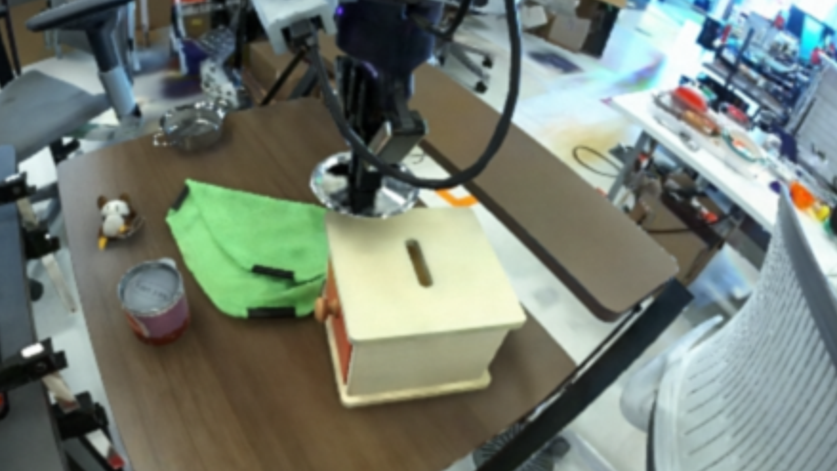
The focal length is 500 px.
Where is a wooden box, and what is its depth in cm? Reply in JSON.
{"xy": [445, 315], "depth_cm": 39.8}
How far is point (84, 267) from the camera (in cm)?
50.2
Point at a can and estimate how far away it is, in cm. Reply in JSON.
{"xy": [168, 332], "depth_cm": 44.8}
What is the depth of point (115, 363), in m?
0.434
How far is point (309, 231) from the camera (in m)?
0.587
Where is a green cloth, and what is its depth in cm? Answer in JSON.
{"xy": [273, 252], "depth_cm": 55.3}
